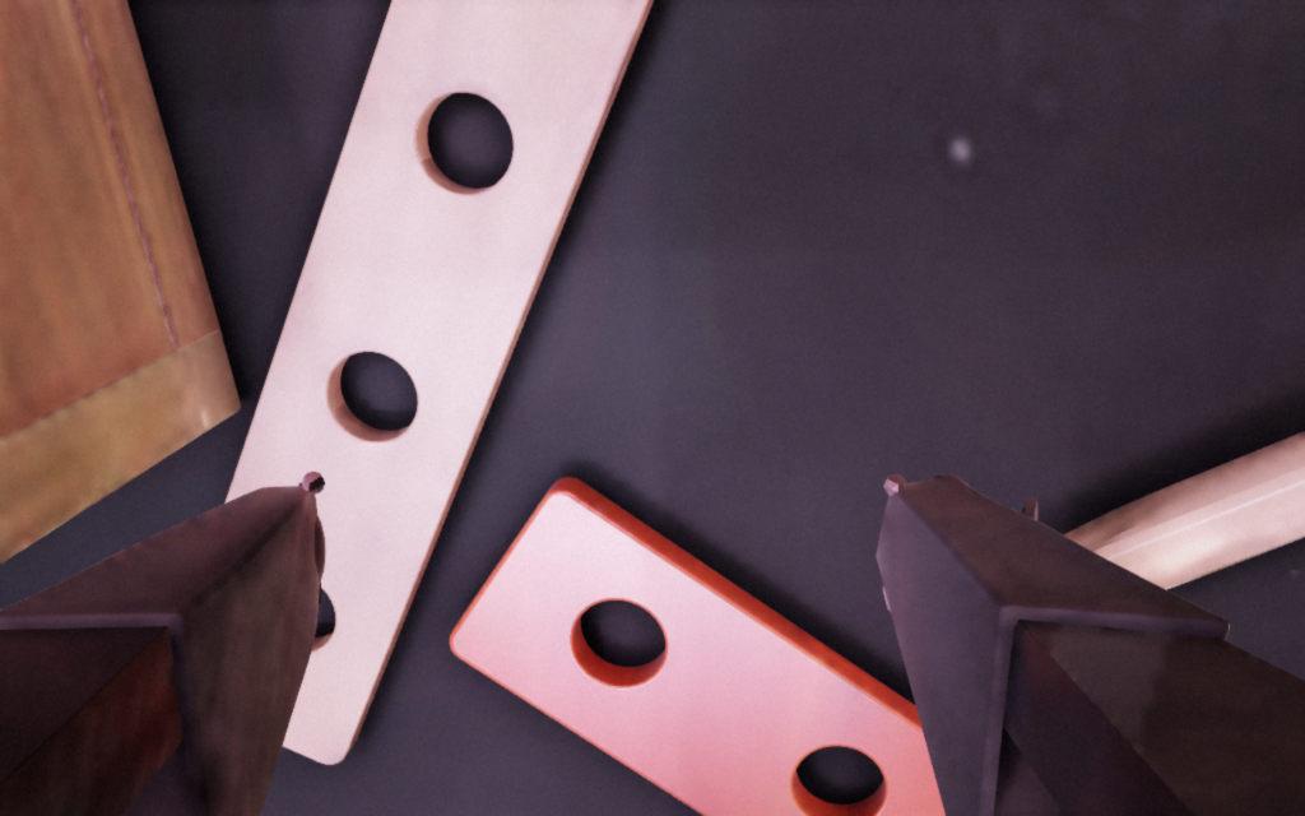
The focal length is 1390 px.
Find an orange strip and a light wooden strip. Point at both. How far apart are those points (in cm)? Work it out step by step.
Orange strip: at (718, 708), depth: about 18.8 cm
Light wooden strip: at (384, 274), depth: about 17.8 cm
Gap in the image plane: about 7.2 cm
Depth gap = 18.8 - 17.8 = 1.0 cm
Straight-line distance = sqrt(gap in the image plane^2 + depth gap^2) = sqrt(7.2^2 + 1.0^2) = 7.3 cm
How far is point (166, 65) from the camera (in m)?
0.180
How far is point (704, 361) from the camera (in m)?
0.181
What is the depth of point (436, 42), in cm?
16.8
